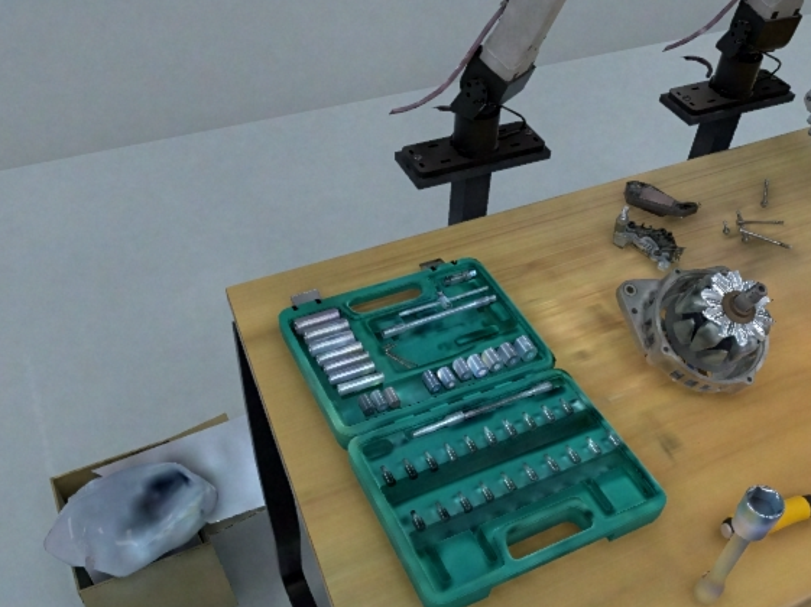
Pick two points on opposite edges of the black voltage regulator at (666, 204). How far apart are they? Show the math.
Physical size ≈ 9.6 cm
Edge pixels: (624, 188), (692, 214)
Size in the image = √((692 - 624)² + (214 - 188)²) = 73 px
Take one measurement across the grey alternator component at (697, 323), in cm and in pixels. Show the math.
Physical size ≈ 14.6 cm
Edge pixels: (674, 267), (725, 391)
Size in the image = √((725 - 674)² + (391 - 267)²) = 134 px
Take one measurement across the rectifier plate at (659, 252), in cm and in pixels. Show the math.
Physical size ≈ 9.5 cm
Edge pixels: (614, 222), (680, 259)
Size in the image = √((680 - 614)² + (259 - 222)²) = 76 px
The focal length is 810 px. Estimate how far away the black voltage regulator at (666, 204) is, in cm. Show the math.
Distance from the camera = focal length · physical size / size in the image = 810 · 9.6 / 73 = 106.5 cm
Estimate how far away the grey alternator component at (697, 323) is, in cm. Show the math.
Distance from the camera = focal length · physical size / size in the image = 810 · 14.6 / 134 = 88.3 cm
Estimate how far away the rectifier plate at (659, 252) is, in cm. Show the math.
Distance from the camera = focal length · physical size / size in the image = 810 · 9.5 / 76 = 101.2 cm
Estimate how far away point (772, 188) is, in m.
1.15
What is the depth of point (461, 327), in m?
0.92
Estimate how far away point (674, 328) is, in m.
0.86
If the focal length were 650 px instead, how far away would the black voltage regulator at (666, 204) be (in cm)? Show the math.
Distance from the camera = focal length · physical size / size in the image = 650 · 9.6 / 73 = 85.5 cm
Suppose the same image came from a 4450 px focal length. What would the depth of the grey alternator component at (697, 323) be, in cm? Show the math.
Distance from the camera = focal length · physical size / size in the image = 4450 · 14.6 / 134 = 484.9 cm
